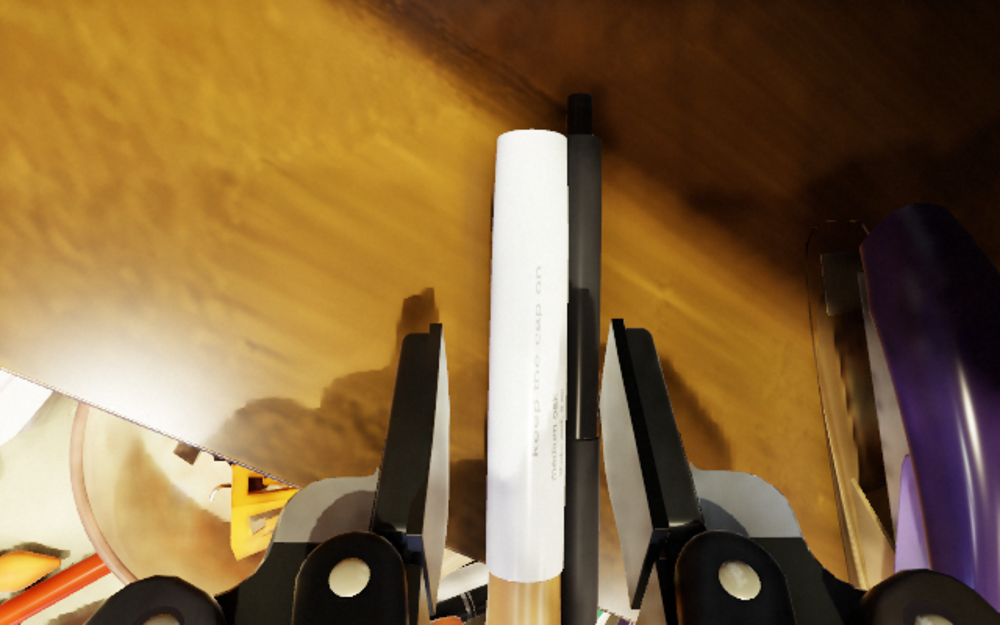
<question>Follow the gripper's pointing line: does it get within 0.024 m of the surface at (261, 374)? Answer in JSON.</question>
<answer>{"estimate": false}</answer>
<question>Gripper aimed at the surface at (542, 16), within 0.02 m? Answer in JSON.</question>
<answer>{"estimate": false}</answer>
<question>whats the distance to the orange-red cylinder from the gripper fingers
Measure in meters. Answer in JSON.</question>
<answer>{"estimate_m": 0.189}</answer>
